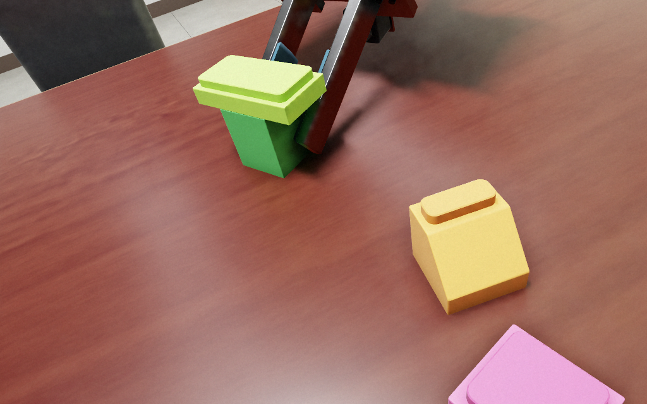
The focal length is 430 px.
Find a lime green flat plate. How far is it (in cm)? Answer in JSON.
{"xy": [254, 91], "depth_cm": 20.2}
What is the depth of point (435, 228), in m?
0.151
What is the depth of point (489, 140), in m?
0.223
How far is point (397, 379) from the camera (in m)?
0.145
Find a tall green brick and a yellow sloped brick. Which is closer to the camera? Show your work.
Tall green brick: pixel (280, 153), depth ≈ 22.5 cm
Yellow sloped brick: pixel (472, 221), depth ≈ 15.1 cm
Comparison: 15.1 < 22.5
Answer: yellow sloped brick
